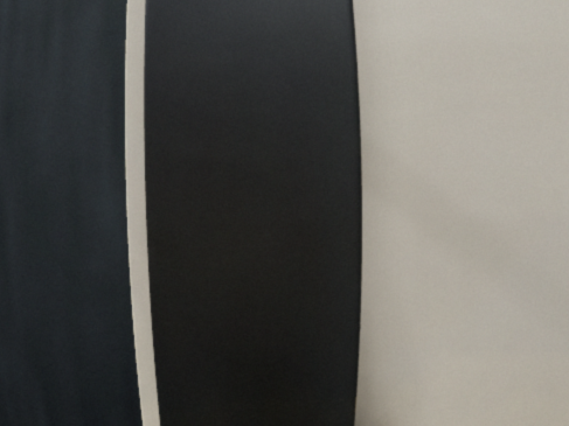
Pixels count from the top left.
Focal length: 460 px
Operator: I want to know how far the point at (533,218) is from the point at (483,278). (in cm)
Robot: Around 1.7 cm
Operator: Has the point at (290,2) got more than 3 cm of space between it and the camera?
Robot: Yes
Operator: Figure out the depth difference between the point at (406,163) and the closer point at (206,197)
(in cm)
Robot: Around 3.1 cm
Operator: From this vantage point, how far off is the point at (483,278) in cm?
Robot: Around 9.3 cm
Operator: Depth reading at the point at (533,218) in cm?
Robot: Around 9.1 cm
Operator: Going by depth from the camera, is the point at (241,117) the nearer one relative to the point at (561,279)?
Robot: Yes
